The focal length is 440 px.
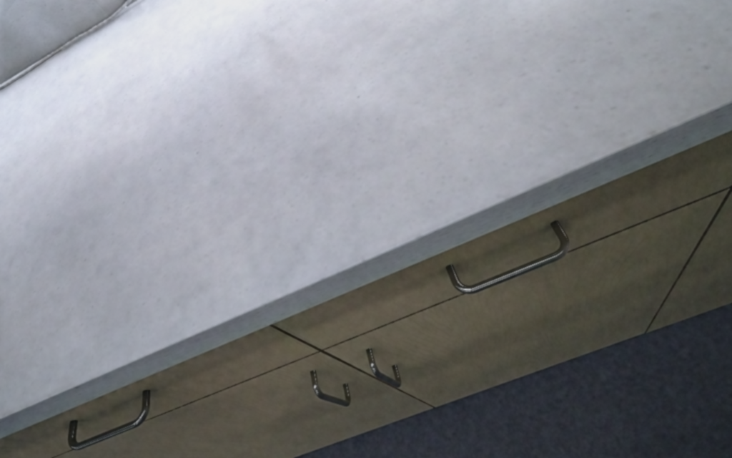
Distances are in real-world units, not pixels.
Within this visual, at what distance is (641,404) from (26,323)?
3.500ft

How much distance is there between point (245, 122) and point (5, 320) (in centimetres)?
30.6

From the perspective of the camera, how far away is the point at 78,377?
1.175 feet

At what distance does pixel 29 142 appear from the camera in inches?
23.15

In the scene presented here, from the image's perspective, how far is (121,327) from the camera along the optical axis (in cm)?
36.6

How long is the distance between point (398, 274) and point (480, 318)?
203 millimetres

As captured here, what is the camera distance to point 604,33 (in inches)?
12.62

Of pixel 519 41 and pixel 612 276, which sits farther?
pixel 612 276

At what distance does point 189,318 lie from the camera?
0.343 m

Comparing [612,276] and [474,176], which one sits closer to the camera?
[474,176]

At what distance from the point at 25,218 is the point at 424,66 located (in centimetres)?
47.9

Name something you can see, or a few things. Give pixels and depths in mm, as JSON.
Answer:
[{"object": "cabinet door", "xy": [443, 361], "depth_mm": 666}]

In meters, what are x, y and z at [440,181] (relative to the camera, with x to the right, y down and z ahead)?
(0.054, -0.034, 0.315)

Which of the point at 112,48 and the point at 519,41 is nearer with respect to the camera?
the point at 519,41

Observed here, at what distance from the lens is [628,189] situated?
37.5cm

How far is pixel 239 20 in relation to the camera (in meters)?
0.530

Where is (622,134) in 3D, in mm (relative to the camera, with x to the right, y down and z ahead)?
(164, -60, 280)

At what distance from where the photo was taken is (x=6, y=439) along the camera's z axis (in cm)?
48.1
